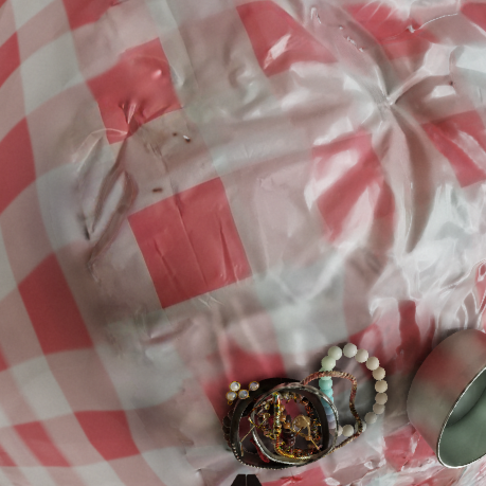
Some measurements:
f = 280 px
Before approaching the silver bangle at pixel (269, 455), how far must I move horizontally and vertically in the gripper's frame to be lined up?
1.6cm to the right and 3.2cm down
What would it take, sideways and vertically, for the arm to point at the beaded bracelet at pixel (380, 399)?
9.4cm to the right and 0.5cm up
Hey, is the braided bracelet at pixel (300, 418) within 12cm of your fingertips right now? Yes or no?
yes
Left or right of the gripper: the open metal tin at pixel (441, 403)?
right
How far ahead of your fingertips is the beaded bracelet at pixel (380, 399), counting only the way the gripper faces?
approx. 6.0cm
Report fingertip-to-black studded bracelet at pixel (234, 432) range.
approx. 5.9cm
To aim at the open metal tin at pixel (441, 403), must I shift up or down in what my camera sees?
up
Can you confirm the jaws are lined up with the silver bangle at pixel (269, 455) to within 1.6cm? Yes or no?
no
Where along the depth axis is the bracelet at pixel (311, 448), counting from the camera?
approx. 18.0cm
